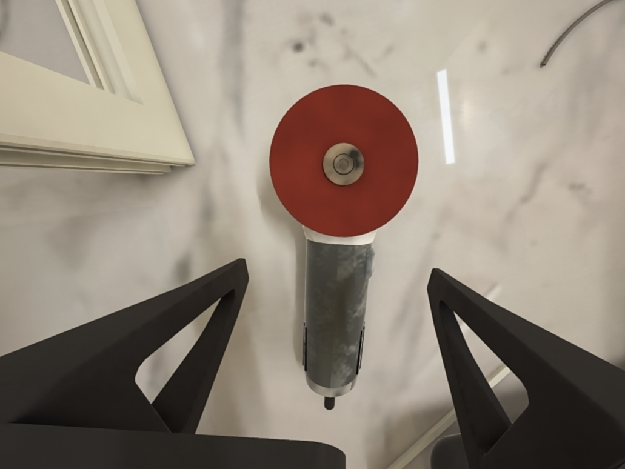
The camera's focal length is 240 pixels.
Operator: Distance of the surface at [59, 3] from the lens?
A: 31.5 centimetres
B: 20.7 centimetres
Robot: B: 20.7 centimetres
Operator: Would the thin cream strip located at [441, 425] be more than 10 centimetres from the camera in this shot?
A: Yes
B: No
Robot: A: Yes
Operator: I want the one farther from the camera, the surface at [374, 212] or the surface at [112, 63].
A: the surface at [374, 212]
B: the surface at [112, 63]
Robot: B: the surface at [112, 63]
